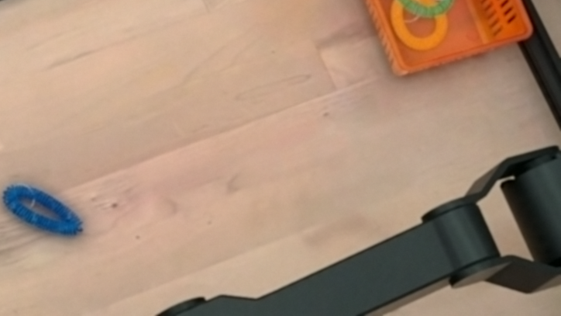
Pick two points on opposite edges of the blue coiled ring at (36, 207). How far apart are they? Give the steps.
Real size ≈ 6.6 cm
Opposite edges: (4, 190), (80, 232)
Size in pixels = sqrt((80 - 4)^2 + (232 - 190)^2) = 87 px
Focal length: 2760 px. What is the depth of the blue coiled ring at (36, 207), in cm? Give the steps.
Depth = focal length * real size / size in pixels = 2760 * 6.6 / 87 = 209.4 cm
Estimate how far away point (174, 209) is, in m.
2.102
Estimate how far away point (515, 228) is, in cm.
213.6
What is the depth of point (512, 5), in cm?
215.0
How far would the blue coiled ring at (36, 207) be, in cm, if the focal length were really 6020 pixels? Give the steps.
Depth = focal length * real size / size in pixels = 6020 * 6.6 / 87 = 456.7 cm
